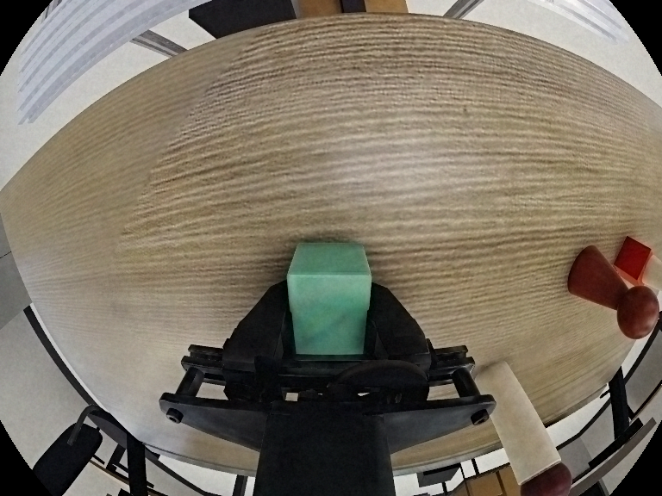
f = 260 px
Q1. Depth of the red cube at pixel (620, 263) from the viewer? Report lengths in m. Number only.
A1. 0.110

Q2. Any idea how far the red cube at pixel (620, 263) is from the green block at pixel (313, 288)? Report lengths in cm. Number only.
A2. 23.7

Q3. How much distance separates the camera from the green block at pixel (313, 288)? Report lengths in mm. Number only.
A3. 87

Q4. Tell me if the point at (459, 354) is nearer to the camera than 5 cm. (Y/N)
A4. N

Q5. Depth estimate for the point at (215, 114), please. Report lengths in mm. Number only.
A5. 92

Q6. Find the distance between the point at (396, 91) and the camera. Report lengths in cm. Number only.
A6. 8.8

